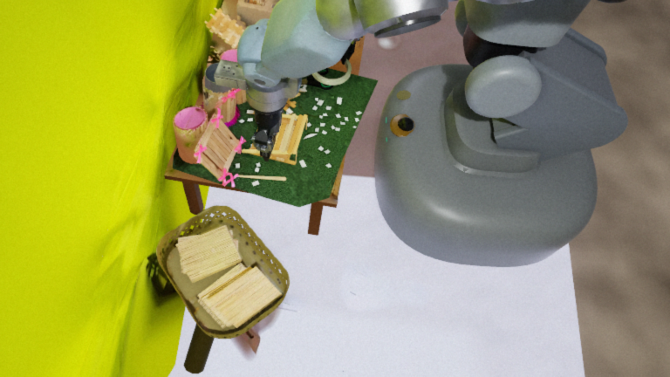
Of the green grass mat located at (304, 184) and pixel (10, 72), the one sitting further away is the green grass mat located at (304, 184).
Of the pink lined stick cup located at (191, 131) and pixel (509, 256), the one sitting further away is pixel (509, 256).
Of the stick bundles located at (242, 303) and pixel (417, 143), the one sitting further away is pixel (417, 143).
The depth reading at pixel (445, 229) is 122 cm.
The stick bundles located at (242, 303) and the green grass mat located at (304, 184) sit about 28 cm from each other.
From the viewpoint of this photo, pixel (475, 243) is 123 cm away.
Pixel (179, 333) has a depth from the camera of 124 cm.
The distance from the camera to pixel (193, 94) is 117 cm.
